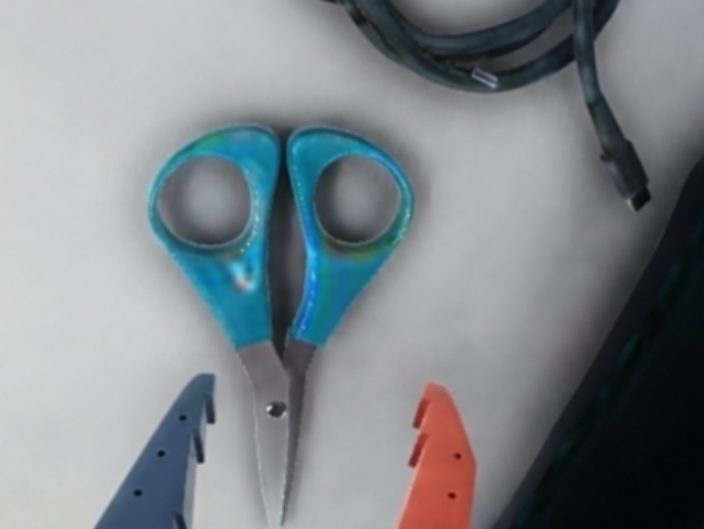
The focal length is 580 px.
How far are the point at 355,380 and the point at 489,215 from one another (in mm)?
58

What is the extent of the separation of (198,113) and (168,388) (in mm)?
75

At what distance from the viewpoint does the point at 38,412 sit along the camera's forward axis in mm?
144

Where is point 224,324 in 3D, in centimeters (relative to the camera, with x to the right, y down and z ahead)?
(-3.0, 1.4, 13.3)

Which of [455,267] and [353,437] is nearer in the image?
[455,267]

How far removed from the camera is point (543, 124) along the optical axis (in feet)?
0.447

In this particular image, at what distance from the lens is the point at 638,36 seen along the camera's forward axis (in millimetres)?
130

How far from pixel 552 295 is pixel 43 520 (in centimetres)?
18.2

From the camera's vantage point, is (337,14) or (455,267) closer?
(337,14)

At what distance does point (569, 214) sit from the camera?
149mm

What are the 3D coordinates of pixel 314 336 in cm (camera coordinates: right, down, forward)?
(-0.9, 1.8, 14.0)

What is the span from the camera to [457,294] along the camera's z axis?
0.503 feet

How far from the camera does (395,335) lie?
155mm

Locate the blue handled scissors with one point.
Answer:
[254,151]

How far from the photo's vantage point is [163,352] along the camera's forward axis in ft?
0.471

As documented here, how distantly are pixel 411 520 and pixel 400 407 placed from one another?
6.8 centimetres

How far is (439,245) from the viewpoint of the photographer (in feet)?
0.477
